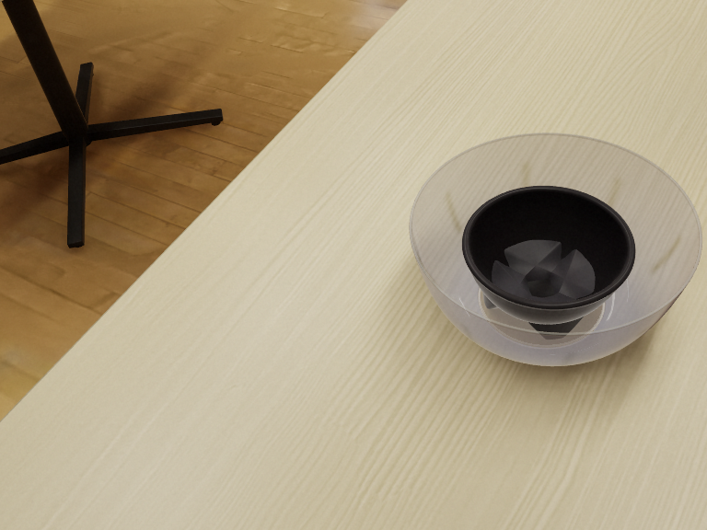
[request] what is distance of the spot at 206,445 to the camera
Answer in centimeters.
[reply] ~58.4 cm
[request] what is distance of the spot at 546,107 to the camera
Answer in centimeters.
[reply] ~80.5 cm
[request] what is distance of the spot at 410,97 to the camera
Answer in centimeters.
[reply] ~83.9 cm
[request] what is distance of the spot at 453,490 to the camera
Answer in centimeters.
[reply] ~54.4 cm
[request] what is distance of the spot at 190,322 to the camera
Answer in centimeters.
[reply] ~66.4 cm
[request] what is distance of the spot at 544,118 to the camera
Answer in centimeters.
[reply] ~79.4 cm
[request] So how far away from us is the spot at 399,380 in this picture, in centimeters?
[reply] ~60.6 cm
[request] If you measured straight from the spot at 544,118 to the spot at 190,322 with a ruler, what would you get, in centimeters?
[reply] ~40.1 cm
